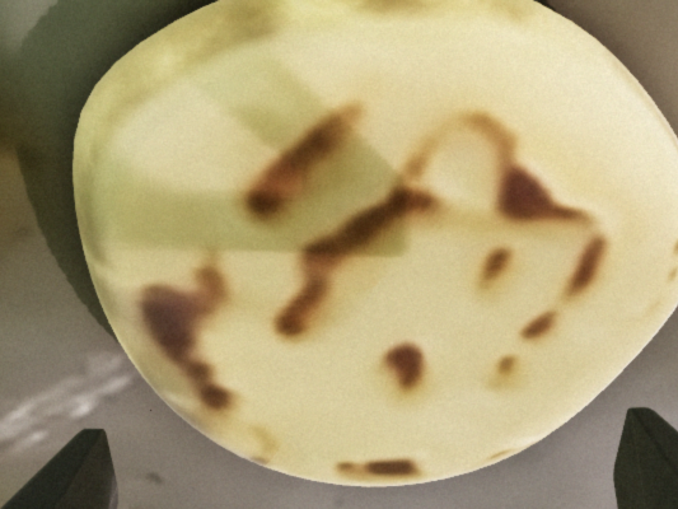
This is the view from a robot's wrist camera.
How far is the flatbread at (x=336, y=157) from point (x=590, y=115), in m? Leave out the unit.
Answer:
0.039
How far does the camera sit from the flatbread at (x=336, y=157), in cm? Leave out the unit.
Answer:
14.5
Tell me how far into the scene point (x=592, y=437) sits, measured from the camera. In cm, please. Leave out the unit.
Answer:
20.9
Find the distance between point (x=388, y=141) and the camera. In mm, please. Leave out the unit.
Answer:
143
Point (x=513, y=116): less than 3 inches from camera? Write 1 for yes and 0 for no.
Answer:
0
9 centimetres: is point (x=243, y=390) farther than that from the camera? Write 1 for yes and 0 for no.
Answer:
1
